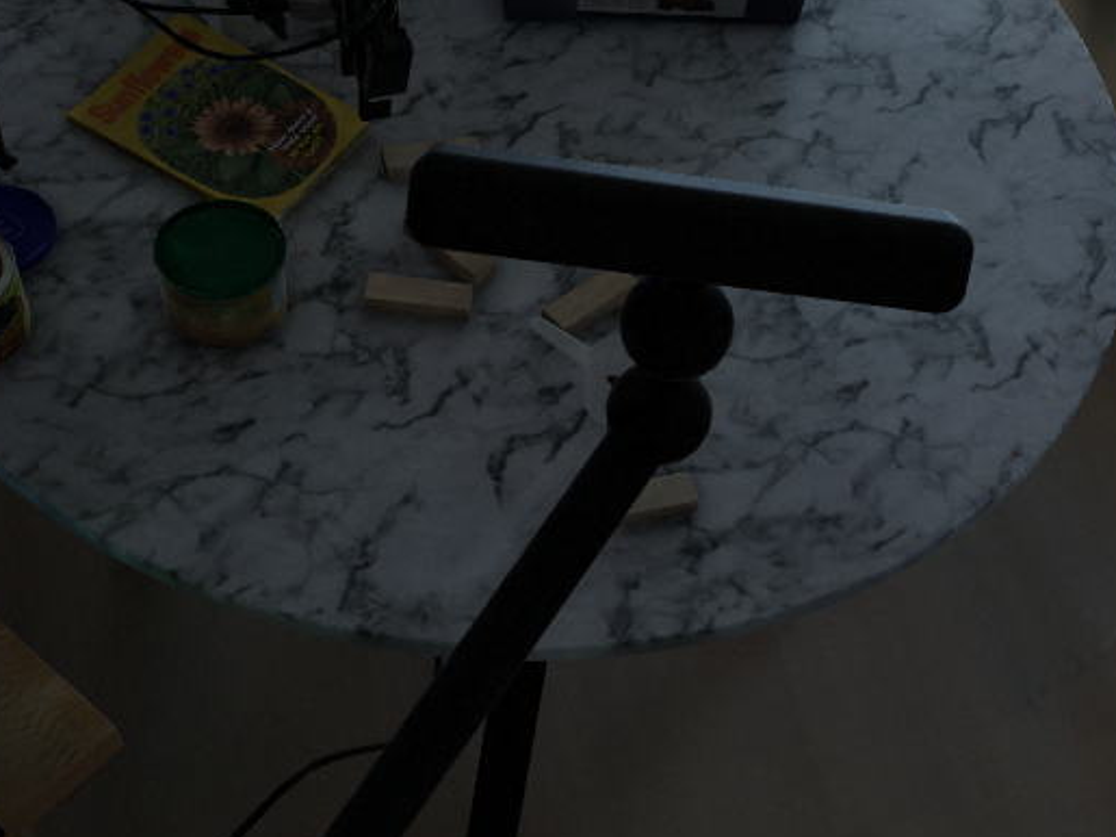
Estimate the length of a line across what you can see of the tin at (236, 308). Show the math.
Physical size ≈ 8.1 cm
Endpoints: (165, 312), (285, 306)
Size in pixels = √((285 − 165)² + (312 − 306)²) = 120 px
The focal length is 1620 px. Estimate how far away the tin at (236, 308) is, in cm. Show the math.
Distance = focal length × physical size / size in pixels = 1620 × 8.1 / 120 = 109.3 cm
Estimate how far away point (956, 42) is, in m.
1.48
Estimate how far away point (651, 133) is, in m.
1.34
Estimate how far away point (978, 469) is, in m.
1.19
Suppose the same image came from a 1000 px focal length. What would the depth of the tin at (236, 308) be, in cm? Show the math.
Distance = focal length × physical size / size in pixels = 1000 × 8.1 / 120 = 67.5 cm
